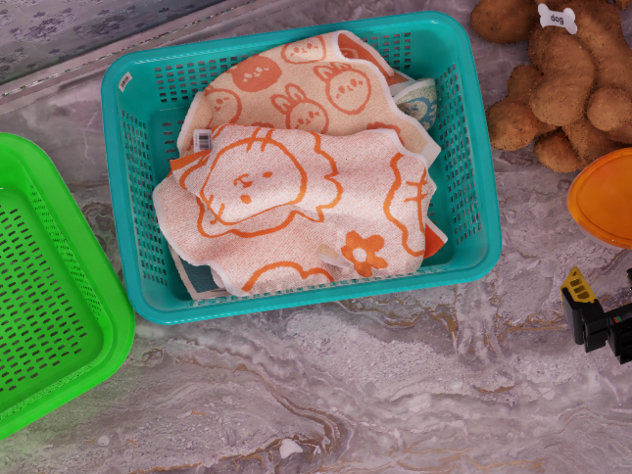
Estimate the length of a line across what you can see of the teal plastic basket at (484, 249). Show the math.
Actual span ≈ 36.0 cm
Edge pixels: (110, 193), (489, 139)
Span in pixels = √((489 - 110)² + (193 - 139)²) = 383 px
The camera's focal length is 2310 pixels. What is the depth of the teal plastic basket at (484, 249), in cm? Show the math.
Depth = focal length × actual span / span in pixels = 2310 × 36.0 / 383 = 217.1 cm
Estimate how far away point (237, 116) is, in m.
2.25
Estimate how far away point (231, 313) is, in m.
2.15
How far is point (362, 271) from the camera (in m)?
2.20
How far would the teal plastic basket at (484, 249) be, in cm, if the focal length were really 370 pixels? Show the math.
Depth = focal length × actual span / span in pixels = 370 × 36.0 / 383 = 34.8 cm
